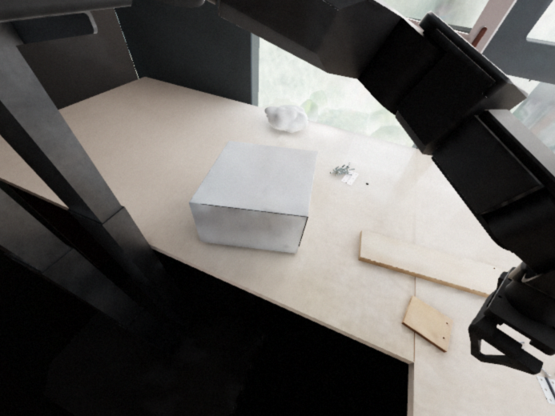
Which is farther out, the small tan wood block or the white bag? The white bag
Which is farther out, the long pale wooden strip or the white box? The long pale wooden strip
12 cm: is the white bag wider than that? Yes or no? Yes
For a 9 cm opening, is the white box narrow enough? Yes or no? No
